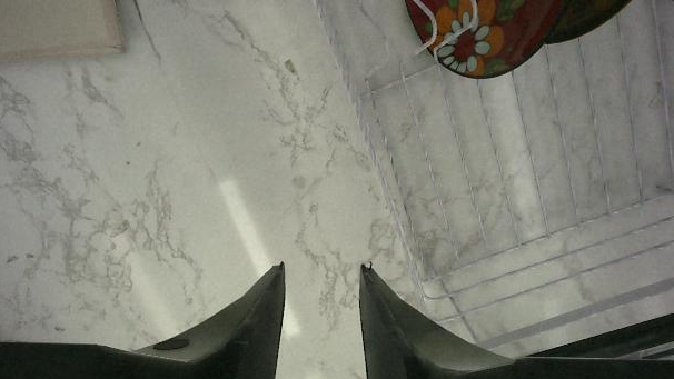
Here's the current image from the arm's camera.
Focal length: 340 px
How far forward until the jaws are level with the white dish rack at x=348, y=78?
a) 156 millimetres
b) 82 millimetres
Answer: a)
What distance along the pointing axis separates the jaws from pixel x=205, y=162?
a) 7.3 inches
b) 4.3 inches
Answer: a)
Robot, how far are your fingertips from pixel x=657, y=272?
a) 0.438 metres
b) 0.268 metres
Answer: a)
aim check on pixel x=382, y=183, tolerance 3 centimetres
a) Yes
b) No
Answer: b)
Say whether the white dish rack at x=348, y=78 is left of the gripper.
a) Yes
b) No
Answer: b)
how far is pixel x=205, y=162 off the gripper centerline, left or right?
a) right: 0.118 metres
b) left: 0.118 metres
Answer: b)
